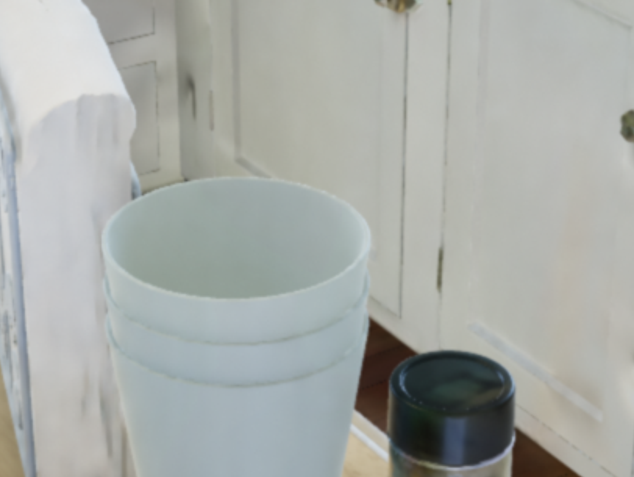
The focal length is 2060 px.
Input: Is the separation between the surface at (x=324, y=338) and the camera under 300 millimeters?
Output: No
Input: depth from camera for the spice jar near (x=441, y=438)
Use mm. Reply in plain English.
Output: I'd estimate 702 millimeters.
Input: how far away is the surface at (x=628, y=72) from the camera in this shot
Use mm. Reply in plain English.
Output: It's roughly 2057 millimeters from the lens.
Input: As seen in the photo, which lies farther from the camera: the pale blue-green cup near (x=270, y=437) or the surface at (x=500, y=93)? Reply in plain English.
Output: That would be the surface at (x=500, y=93).
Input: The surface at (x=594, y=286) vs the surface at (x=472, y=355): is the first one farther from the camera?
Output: Yes
